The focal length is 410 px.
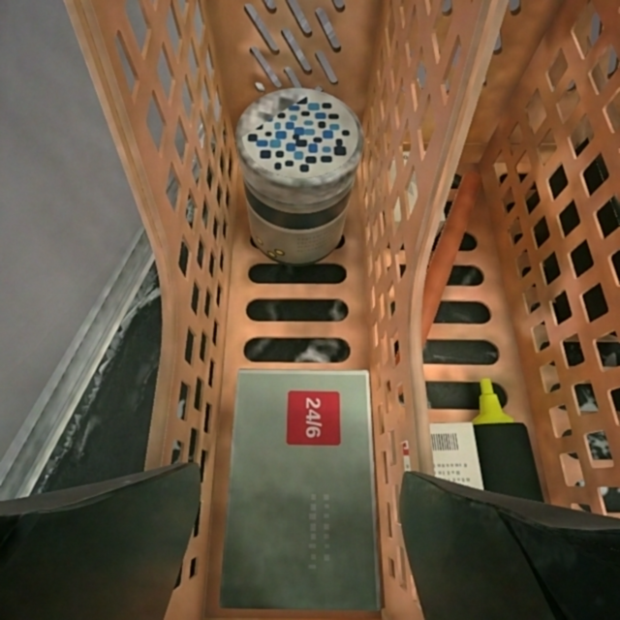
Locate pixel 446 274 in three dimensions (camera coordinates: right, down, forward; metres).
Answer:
(0.077, -0.020, 0.230)

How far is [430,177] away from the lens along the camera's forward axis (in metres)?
0.12

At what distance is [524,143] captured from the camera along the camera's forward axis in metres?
0.22

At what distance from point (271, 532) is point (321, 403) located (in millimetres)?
31

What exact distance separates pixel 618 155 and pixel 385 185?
3.44 inches

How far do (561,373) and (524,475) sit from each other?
4.9 cm

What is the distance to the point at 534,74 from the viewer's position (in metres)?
0.21

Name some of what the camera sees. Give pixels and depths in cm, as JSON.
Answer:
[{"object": "reddish-brown pen", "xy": [439, 265], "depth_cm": 23.1}]

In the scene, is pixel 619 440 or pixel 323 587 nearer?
pixel 323 587

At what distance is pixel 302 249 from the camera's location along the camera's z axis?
226 millimetres

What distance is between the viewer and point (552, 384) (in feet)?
0.71

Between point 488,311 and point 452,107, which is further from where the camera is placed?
point 488,311

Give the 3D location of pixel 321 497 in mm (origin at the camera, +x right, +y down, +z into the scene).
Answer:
(3, 44, 95)

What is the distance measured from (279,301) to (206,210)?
0.08 meters

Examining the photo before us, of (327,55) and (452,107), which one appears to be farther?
(327,55)

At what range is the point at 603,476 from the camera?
161 mm

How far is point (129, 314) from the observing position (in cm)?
23.8

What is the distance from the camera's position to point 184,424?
5.92 inches
